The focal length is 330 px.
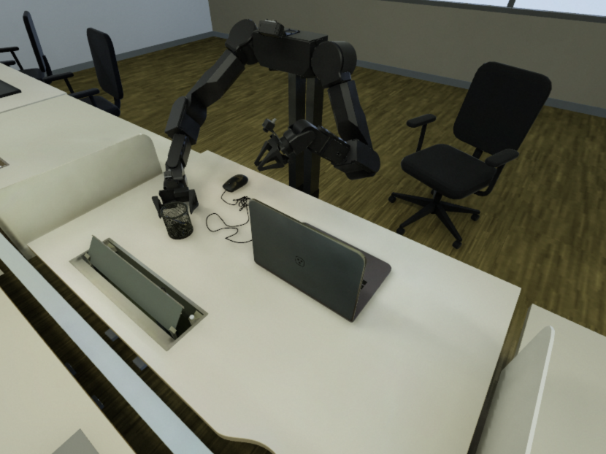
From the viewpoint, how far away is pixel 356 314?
0.87 meters

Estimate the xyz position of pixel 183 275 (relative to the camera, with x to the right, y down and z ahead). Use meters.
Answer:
(-0.361, 0.148, 0.977)

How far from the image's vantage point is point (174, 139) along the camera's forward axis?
4.083 feet

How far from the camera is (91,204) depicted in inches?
47.60

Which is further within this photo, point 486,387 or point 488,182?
point 488,182

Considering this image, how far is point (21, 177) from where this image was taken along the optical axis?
142.8 centimetres

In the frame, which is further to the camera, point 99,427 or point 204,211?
point 204,211

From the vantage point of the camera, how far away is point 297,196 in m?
1.28

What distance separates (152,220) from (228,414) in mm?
742

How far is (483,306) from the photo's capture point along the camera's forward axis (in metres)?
0.91

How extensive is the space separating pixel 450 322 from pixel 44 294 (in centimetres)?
93.2

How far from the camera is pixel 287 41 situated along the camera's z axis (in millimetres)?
1156

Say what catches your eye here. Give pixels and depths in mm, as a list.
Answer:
- dark grey laptop [278,244]: 871 mm
- wheeled office chair [447,174]: 2088 mm
- black mesh pen cup [177,232]: 1116 mm
- white desk divider [93,174]: 1171 mm

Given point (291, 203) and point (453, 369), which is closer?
point (453, 369)

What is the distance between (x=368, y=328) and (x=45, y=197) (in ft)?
3.66

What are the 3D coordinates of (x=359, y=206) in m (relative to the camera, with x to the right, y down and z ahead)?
(0.444, -0.160, 2.594)

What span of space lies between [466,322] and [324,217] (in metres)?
0.56

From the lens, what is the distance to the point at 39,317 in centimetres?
179.5
